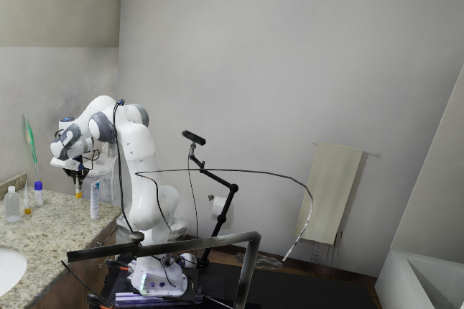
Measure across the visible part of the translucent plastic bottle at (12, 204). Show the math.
True size ~ 13.7 cm
Endpoints: (12, 193), (12, 223)
Size in pixels = 223 - 193 = 30 px
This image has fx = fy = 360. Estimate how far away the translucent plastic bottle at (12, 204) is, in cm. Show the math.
Distance from the camera = focal length * true size / size in pixels = 360 * 13.7 / 30 = 164.4 cm
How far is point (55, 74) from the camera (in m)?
2.02
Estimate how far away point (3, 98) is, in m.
1.67
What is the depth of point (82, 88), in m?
2.33
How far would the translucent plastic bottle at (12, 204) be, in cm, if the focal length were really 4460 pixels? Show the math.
Distance from the camera = focal length * true size / size in pixels = 4460 * 13.7 / 30 = 2036.7 cm
